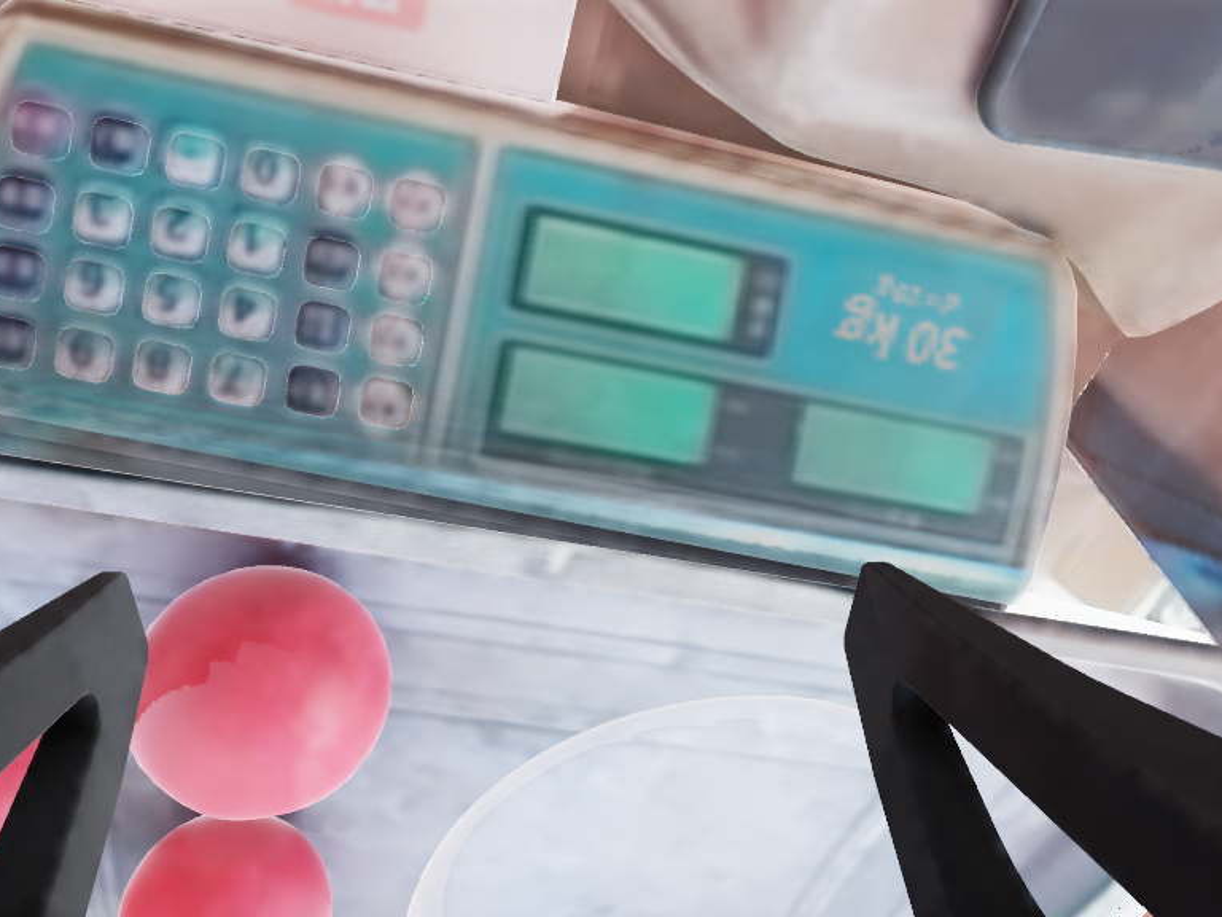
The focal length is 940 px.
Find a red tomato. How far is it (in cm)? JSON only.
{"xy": [236, 674], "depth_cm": 18.5}
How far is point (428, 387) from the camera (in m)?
0.237
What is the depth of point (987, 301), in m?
0.249
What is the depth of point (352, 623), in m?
0.201
